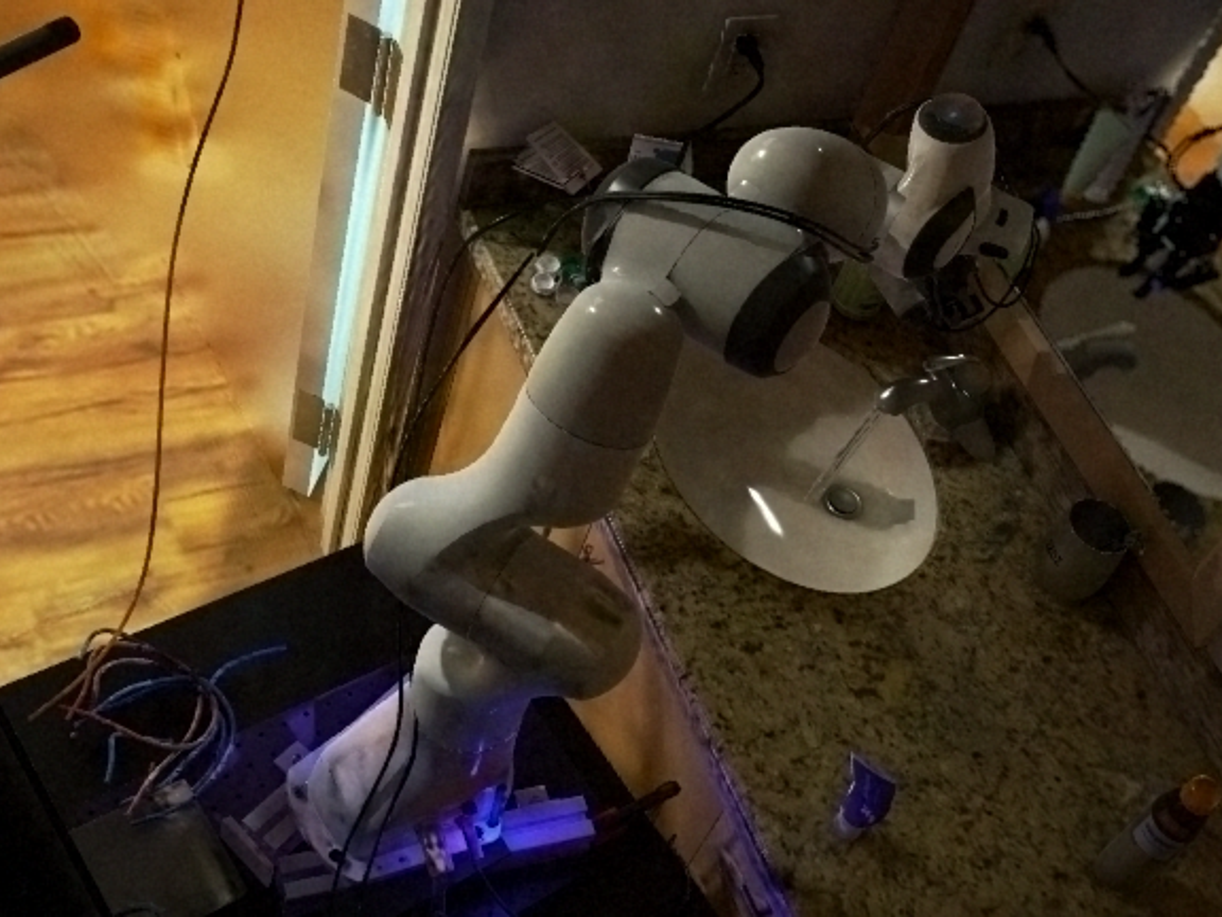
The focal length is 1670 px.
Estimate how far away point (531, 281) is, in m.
2.031
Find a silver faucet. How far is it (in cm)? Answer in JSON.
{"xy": [972, 431], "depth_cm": 206.2}
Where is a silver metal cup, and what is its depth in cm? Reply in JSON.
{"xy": [1078, 531], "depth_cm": 196.9}
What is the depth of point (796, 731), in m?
1.746
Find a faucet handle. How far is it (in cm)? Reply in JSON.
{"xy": [972, 374], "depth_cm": 201.3}
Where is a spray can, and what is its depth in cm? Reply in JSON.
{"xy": [1157, 820], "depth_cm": 163.7}
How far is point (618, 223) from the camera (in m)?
1.316
